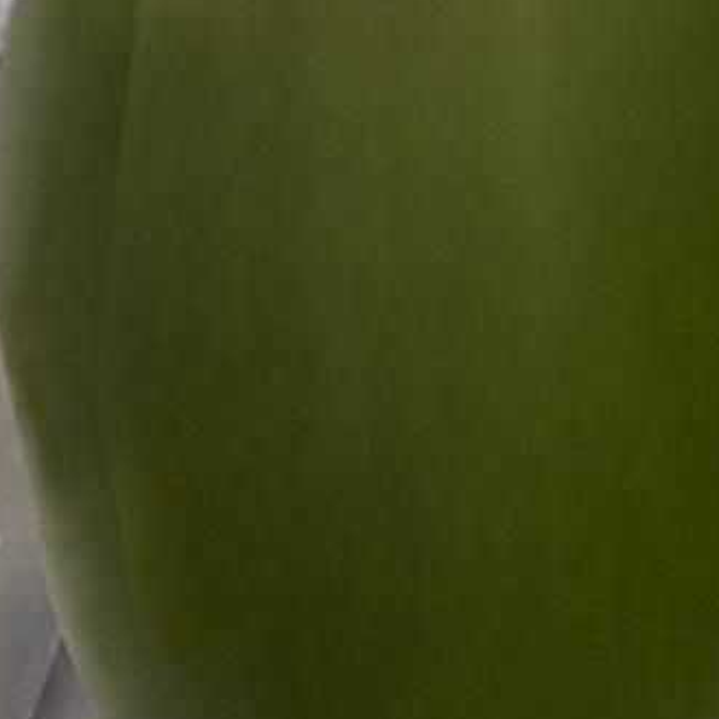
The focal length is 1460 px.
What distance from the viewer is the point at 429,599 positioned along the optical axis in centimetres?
7.4

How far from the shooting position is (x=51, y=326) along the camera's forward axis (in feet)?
0.252

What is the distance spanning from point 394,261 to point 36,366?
0.079 ft

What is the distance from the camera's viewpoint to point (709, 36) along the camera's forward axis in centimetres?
6.6

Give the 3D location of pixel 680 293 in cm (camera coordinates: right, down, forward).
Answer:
(1.5, -0.3, 6.8)

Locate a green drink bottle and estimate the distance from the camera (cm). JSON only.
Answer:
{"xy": [551, 715], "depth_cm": 7.9}

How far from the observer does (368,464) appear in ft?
0.228

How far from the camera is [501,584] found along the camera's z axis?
2.89 inches

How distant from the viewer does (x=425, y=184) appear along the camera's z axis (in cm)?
6.5

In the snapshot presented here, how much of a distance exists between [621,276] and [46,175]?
2.9cm

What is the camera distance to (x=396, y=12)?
0.206ft

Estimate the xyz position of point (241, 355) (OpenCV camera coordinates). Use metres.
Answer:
(-0.006, 0.000, 0.070)

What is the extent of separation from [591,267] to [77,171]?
2.6 cm

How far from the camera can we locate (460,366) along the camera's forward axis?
0.067 m

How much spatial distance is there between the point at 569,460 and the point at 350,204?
16 millimetres
